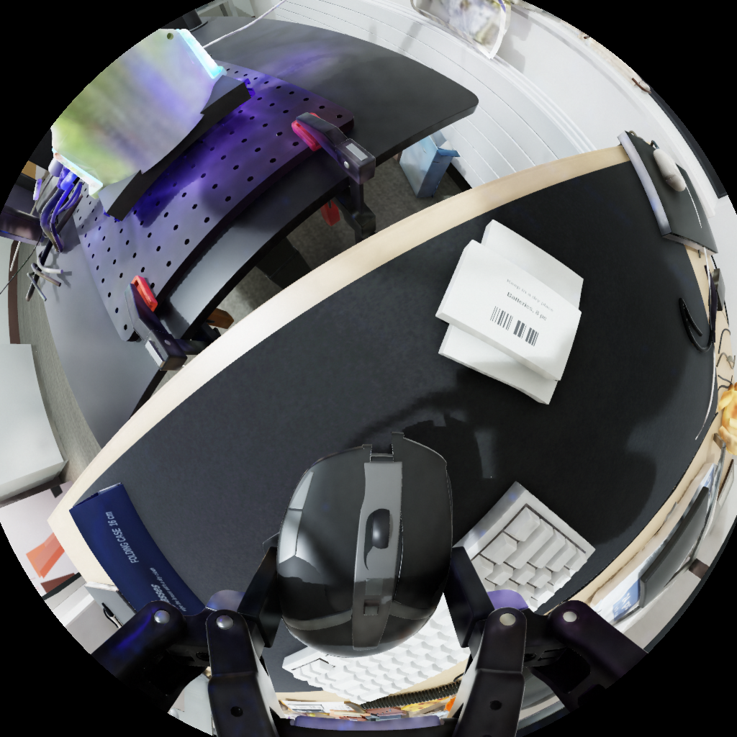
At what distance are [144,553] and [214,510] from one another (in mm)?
119

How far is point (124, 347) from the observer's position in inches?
7.91

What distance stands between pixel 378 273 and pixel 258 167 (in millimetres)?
154

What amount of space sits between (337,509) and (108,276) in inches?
12.47

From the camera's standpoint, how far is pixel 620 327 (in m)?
0.166

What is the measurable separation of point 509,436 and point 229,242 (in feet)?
0.869

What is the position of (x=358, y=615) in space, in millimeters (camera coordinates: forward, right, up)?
(67, -3, -84)

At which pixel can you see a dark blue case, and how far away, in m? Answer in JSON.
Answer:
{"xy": [109, 520], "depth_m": 0.144}

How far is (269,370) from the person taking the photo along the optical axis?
0.167 m

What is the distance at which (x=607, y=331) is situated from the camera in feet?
0.544

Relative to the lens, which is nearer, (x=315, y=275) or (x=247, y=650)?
(x=247, y=650)

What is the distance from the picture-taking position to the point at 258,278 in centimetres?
91.0

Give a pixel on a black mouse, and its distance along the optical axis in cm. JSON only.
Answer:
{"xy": [334, 563], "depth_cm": 7.4}

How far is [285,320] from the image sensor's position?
17.0 centimetres

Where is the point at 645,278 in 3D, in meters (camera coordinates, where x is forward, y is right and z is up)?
(0.163, 0.277, 0.090)

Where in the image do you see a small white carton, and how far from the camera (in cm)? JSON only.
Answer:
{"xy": [532, 314], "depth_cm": 13.8}

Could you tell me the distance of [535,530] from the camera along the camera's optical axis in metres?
0.147

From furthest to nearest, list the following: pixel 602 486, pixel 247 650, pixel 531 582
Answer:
pixel 602 486 → pixel 531 582 → pixel 247 650

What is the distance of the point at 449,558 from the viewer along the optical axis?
0.081 m

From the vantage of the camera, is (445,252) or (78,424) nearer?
(445,252)
